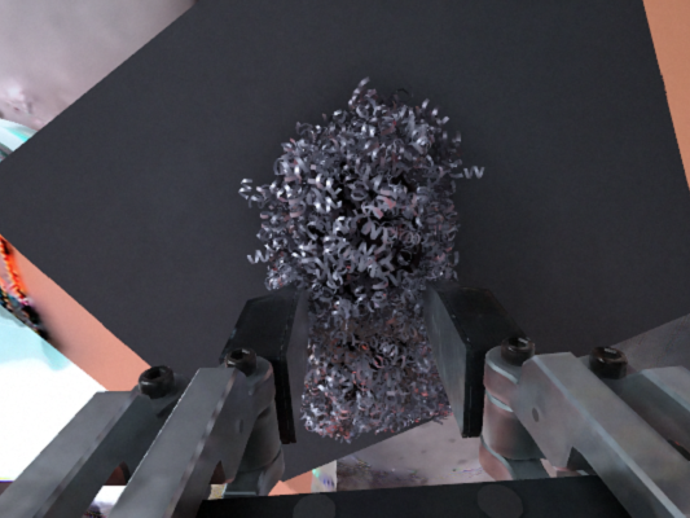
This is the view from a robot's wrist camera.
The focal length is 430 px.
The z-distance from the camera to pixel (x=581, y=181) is 15 cm.
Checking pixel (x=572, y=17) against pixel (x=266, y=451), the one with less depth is pixel (x=266, y=451).
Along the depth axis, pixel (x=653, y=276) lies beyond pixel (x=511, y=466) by 10 cm.
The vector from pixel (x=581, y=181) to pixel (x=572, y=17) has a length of 5 cm.
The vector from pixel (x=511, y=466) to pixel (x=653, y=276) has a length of 14 cm.
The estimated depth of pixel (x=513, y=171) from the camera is 15 cm.
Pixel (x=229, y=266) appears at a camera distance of 16 cm.
